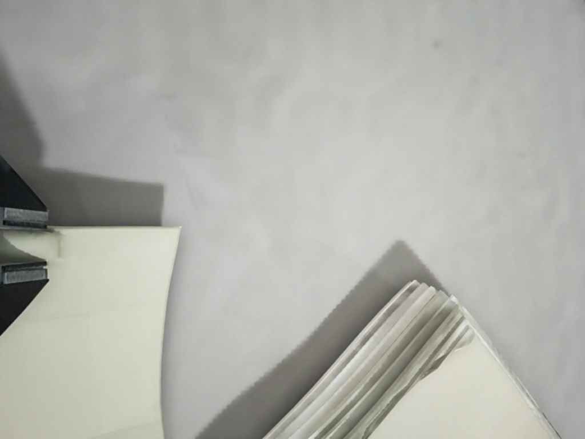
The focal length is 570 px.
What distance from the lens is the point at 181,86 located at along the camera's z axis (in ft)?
0.69

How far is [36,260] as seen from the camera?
0.15 meters

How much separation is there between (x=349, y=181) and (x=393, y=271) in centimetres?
4.2

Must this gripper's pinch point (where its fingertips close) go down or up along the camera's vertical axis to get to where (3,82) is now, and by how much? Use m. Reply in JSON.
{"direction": "up", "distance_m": 0.053}

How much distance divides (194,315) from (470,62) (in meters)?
0.16

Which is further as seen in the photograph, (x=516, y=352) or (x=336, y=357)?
(x=516, y=352)

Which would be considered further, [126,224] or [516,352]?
[516,352]

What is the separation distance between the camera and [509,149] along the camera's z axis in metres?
0.26

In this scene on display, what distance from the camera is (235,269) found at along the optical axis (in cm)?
21.5

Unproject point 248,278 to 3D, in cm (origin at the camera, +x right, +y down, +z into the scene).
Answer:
(-1.7, 2.2, 21.7)

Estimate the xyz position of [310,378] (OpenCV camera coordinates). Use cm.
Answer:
(0.7, 6.3, 22.4)

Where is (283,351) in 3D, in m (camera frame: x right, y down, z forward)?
(-0.003, 0.051, 0.221)

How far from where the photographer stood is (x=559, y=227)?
27.0 centimetres

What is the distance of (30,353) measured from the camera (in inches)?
7.12

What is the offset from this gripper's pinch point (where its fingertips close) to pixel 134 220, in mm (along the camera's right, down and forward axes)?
(25, -7, 47)

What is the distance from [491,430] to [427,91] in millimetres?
139

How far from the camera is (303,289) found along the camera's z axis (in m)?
0.22

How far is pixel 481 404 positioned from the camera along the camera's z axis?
0.20 meters

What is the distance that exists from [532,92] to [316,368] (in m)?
0.16

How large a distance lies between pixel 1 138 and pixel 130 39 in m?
0.06

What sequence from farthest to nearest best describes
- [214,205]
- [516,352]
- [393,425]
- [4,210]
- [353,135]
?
[516,352] → [353,135] → [214,205] → [393,425] → [4,210]

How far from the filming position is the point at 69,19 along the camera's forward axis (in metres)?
0.20

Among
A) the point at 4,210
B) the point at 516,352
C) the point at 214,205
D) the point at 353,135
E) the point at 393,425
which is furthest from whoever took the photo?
the point at 516,352

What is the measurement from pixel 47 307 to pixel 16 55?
0.283 ft

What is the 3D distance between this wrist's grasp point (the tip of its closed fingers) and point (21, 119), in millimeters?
55

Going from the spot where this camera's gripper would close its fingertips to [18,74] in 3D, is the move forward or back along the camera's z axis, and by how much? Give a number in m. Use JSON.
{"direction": "forward", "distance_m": 0.036}

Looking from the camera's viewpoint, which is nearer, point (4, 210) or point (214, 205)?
point (4, 210)
